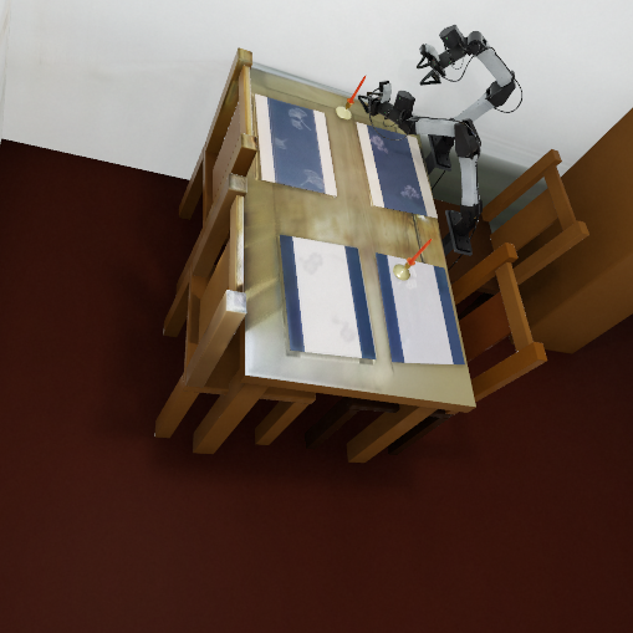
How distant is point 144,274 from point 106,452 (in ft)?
2.574

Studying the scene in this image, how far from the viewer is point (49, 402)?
240.9 cm

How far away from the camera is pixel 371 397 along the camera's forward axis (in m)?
2.073

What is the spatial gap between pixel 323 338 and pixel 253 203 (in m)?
0.548

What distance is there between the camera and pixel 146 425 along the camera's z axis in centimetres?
250.4

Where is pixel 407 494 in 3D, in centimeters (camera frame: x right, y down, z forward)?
(38.9, 75.4, 279.8)

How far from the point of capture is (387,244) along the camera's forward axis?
2.407 metres

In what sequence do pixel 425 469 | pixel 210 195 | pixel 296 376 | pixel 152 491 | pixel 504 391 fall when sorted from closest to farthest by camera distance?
1. pixel 296 376
2. pixel 152 491
3. pixel 210 195
4. pixel 425 469
5. pixel 504 391

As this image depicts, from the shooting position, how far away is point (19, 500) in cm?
222.0

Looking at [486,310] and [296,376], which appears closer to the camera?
[296,376]

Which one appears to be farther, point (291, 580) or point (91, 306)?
point (91, 306)

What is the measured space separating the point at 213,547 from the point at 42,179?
5.547 feet

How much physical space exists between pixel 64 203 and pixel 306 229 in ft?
3.928

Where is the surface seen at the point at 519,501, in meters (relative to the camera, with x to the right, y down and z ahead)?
(0.939, 0.856, 3.011)

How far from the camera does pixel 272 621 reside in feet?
7.676

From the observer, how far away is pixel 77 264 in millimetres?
2723

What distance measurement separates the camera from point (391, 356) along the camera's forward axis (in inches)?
84.27
